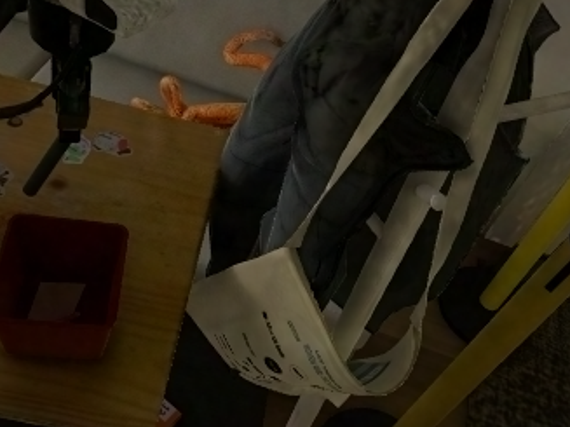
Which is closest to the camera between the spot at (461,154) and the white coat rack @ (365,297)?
The spot at (461,154) is the nearer one.

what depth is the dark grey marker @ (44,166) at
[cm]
It's roughly 72.5 centimetres from the lens.

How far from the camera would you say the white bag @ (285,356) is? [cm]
That's 89.0 centimetres.

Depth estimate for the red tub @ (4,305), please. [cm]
Looks like 74.3 centimetres.

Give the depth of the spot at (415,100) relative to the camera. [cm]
About 65.7 centimetres from the camera.

